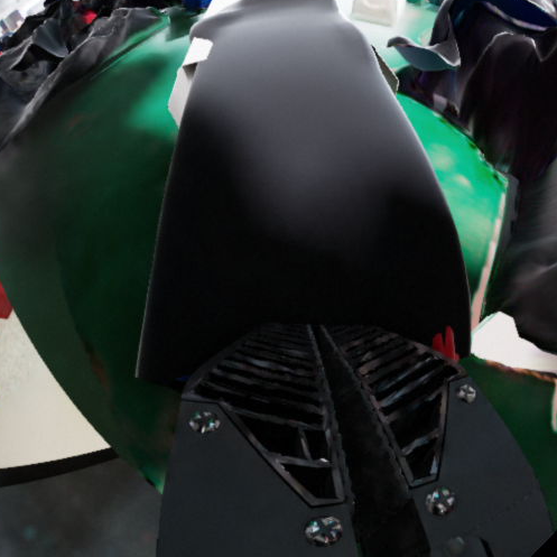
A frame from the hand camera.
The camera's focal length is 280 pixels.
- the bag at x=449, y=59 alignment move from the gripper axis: Right 4.3in / up 5.2in.
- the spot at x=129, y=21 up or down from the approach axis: Up.
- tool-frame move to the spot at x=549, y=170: Right 5.9in / up 2.7in / forward 0.7in.
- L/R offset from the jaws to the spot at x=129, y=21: Left 7.3in.
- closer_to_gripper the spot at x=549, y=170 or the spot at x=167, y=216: The spot at x=167, y=216.
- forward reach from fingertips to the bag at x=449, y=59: 2.8in.
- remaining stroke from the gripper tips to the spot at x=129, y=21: 10.8in.
